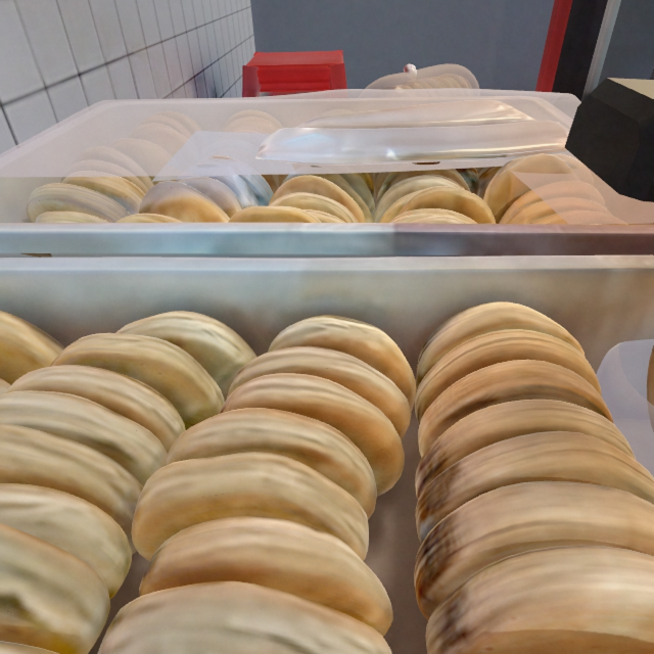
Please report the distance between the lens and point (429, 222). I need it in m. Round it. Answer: 0.34
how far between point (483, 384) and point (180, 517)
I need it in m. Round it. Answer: 0.14
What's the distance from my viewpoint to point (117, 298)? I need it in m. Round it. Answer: 0.29
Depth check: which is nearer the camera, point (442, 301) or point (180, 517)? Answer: point (180, 517)
